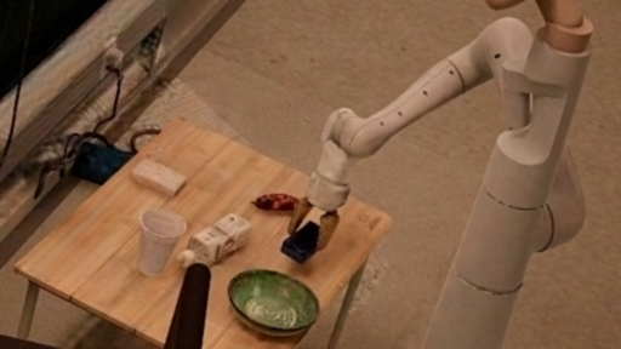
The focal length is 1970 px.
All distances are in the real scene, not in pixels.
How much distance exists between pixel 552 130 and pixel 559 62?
16.1 centimetres

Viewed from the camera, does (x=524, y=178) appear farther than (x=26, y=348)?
Yes

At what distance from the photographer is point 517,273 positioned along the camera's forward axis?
4126 mm

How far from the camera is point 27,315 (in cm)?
426.5

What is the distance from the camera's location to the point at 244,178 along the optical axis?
4681 mm

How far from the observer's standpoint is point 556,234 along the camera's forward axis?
163.00 inches

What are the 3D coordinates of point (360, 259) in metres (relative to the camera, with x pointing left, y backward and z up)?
(-0.116, -4.534, -0.197)

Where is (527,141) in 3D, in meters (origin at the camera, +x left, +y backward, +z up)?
(-0.438, -3.984, 0.068)

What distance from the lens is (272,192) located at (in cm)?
466.6

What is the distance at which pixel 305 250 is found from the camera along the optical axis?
14.340ft

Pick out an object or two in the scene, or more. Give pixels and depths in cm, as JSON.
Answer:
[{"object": "green ceramic bowl", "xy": [267, 297], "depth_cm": 430.8}, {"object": "plastic cup", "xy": [166, 229], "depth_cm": 428.2}, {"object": "pale flat box", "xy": [151, 171], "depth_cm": 456.0}, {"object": "dark blue block", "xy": [298, 244], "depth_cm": 438.4}, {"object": "white bottle", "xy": [205, 242], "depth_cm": 432.4}]

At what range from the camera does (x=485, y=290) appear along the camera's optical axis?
4138 mm

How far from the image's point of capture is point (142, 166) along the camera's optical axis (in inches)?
179.79

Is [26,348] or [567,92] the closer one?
[26,348]

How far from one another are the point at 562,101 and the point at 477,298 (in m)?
0.498

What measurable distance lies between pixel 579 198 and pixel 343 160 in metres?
0.520

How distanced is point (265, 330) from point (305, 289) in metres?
0.182

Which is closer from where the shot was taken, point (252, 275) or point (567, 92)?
point (567, 92)
